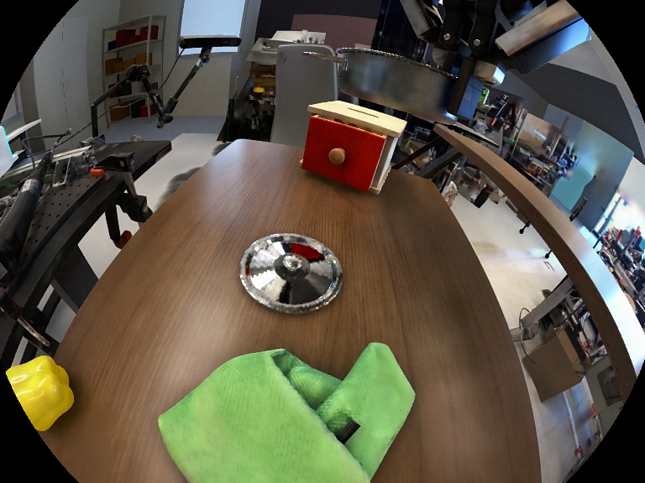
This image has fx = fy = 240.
Q1. Is the wooden box located at (333,144) further away from the camera than the pot lid located at (292,258)? Write 1 for yes and 0 for no.
A1. 1

Q2. I want to know how far the silver pot located at (385,87) is from the camera.
A2. about 10.8 centimetres

Q3. If you measured from the camera, would the green cloth located at (295,407) or the point at (364,262) be closer?
A3. the green cloth located at (295,407)

Q4. Work out whether the point at (478,448) or the point at (516,406) is the more distant one.
A4. the point at (516,406)

Q5. Which is at less depth: the point at (549,230) or the point at (426,457)?
A5. the point at (426,457)

Q6. Estimate the distance that separates the pot lid located at (292,258) and the silver pot located at (385,87).
A6. about 15.9 centimetres

